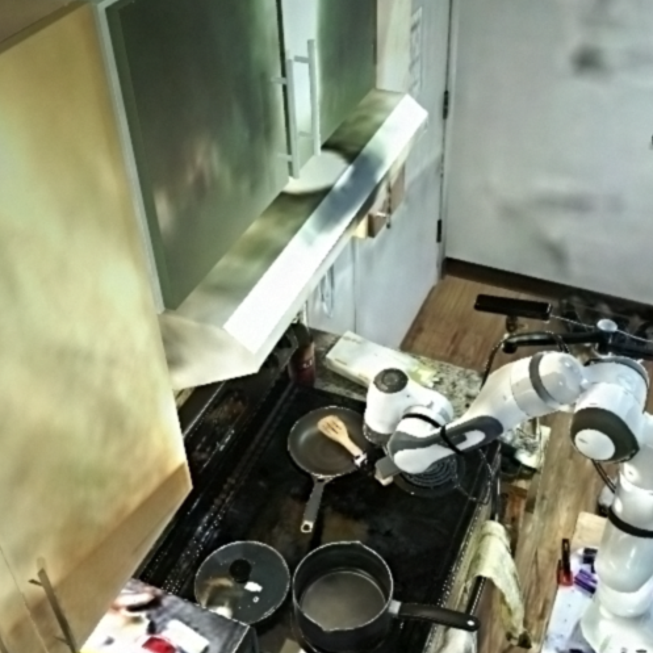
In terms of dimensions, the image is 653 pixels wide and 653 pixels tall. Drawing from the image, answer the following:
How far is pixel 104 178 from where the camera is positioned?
1049 mm

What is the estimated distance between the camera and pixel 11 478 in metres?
1.030

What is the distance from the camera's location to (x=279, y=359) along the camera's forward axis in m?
2.232

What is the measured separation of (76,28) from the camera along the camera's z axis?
0.939 m

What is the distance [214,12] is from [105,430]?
0.567 m

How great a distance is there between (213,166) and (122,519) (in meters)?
0.525

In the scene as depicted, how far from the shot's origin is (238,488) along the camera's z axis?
7.063 feet

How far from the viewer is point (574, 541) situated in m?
2.157

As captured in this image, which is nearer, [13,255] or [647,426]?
[13,255]

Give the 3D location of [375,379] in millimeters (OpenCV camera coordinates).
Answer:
(99, 106, 1788)

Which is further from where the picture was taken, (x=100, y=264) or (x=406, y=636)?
(x=406, y=636)

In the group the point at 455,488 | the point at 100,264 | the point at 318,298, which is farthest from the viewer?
the point at 318,298

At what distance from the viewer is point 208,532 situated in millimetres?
2051

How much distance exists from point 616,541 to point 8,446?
1.130 meters

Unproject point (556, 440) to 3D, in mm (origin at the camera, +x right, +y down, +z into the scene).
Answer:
(897, 446, 3418)

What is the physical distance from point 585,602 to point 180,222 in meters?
1.383

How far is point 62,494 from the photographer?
3.720 feet
